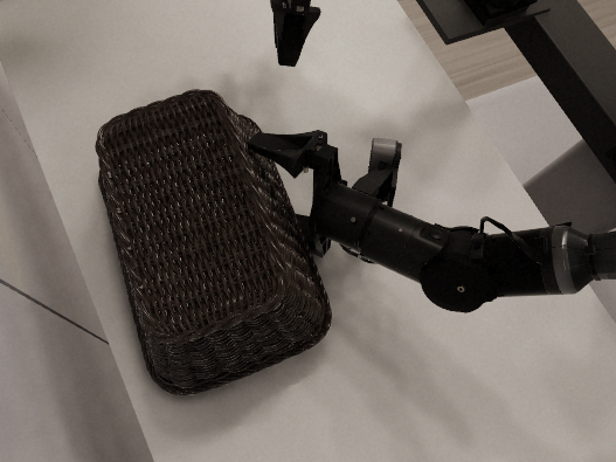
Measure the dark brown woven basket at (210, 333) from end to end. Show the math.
Real span: about 28.4 cm
Edges: (160, 100), (251, 374)
Apparent span = sqrt((251 - 160)^2 + (374 - 100)^2) = 289 px
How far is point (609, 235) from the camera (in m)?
0.351
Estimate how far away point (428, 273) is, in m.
0.415
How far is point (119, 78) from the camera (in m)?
0.591
